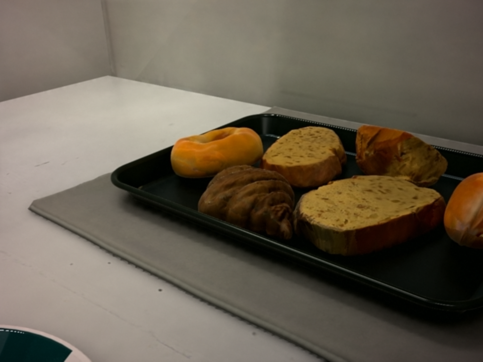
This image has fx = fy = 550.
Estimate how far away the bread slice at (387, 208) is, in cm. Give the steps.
Physical size ≈ 12.0 cm
Endpoints: (294, 231), (441, 195)
Size in pixels = √((441 − 294)² + (231 − 195)²) = 151 px
Depth = focal length × physical size ÷ size in pixels = 550 × 12.0 ÷ 151 = 43.7 cm
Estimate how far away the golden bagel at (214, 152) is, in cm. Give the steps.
Physical size ≈ 9.0 cm
Endpoints: (171, 163), (261, 141)
Size in pixels = √((261 − 171)² + (163 − 141)²) = 93 px
Depth = focal length × physical size ÷ size in pixels = 550 × 9.0 ÷ 93 = 53.2 cm
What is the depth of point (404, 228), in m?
0.401
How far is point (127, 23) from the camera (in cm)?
96.4
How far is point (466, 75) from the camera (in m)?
0.595
